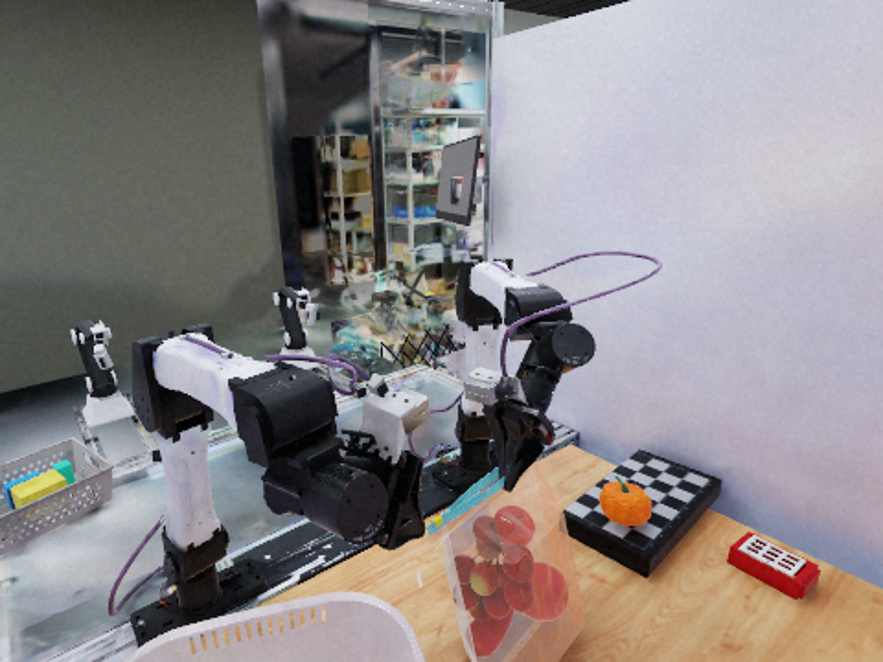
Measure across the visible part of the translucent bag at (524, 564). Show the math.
True size ≈ 17.3 cm
Endpoints: (451, 590), (571, 549)
Apparent size = sqrt((571 - 451)^2 + (590 - 549)^2) = 127 px
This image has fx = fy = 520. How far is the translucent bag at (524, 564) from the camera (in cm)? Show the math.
Distance = focal length * true size / apparent size = 520 * 17.3 / 127 = 70.8 cm
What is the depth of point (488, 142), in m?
1.33
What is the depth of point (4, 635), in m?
0.80
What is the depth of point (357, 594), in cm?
64.9
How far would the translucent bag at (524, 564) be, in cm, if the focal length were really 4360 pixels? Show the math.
Distance = focal length * true size / apparent size = 4360 * 17.3 / 127 = 593.9 cm
